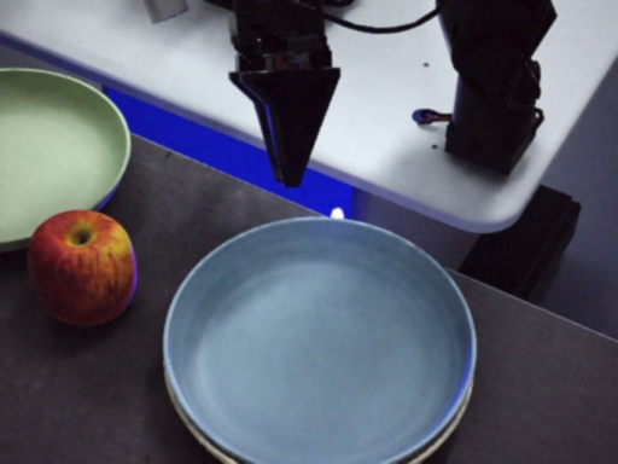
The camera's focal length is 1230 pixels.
Prompt: In this picture, how far from the camera is the blue plate at (x=302, y=343) in mm?
Response: about 799 millimeters

Prompt: What's the z-distance of the red apple at (x=93, y=271) from the camera in mm?
Response: about 783 millimeters

Prompt: how far is the blue plate at (x=302, y=343) from the red apple at (x=93, y=271) in real life
Use mm.
Response: about 142 millimeters

